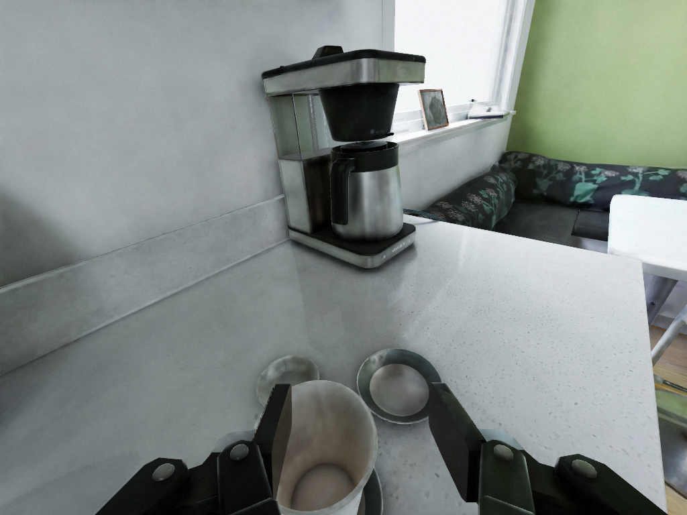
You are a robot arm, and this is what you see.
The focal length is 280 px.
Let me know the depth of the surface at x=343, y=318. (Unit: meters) 0.420 meters or so.
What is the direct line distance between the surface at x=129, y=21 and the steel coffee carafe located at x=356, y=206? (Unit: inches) It's about 16.5 inches.
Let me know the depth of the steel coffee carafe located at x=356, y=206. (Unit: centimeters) That's 52.1 centimeters.
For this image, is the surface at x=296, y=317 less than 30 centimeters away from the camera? no
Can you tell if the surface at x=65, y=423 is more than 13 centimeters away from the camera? yes
